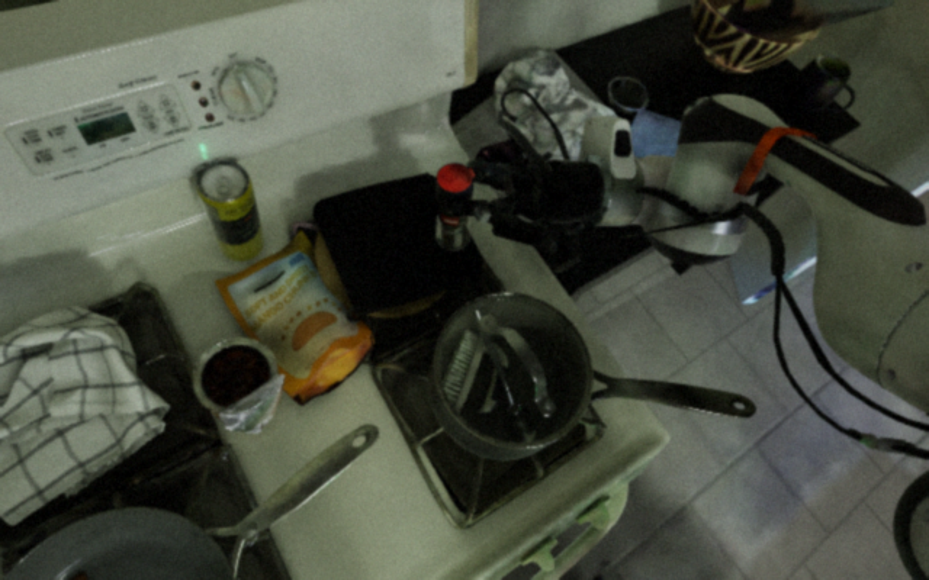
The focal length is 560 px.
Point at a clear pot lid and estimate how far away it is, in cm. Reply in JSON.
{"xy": [545, 387], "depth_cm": 55.4}
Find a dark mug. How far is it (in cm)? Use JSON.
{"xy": [833, 73], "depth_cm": 127.1}
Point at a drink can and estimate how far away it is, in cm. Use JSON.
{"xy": [246, 234], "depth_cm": 66.6}
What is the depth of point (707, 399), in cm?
58.1
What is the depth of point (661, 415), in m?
1.71
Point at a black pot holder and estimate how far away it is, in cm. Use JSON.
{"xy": [378, 254], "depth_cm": 69.8}
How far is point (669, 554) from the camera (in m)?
1.53
